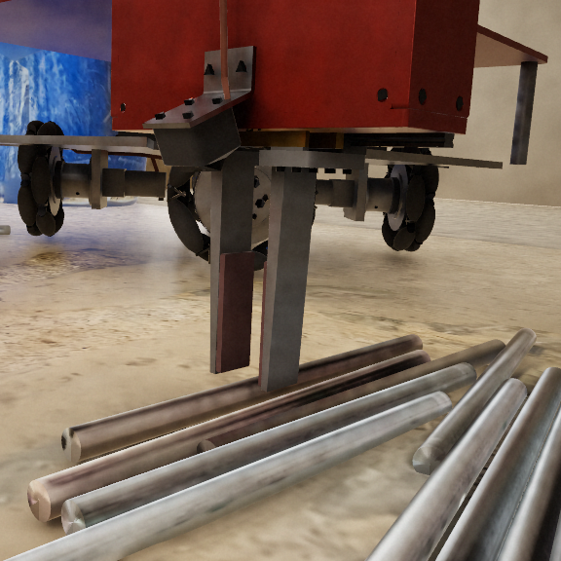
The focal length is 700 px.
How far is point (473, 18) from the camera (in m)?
0.248
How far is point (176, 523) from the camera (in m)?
0.197
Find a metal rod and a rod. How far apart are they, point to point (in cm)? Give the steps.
Metal rod: pixel (445, 478), depth ≈ 21.7 cm
Rod: pixel (233, 491), depth ≈ 21.3 cm
Difference in the image plane ≈ 6.6 cm
Depth difference = 21.7 - 21.3 = 0.4 cm
Total distance = √(difference in the image plane² + depth difference²) = √(6.6² + 0.4²) = 6.6 cm
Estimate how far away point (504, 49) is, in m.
0.803
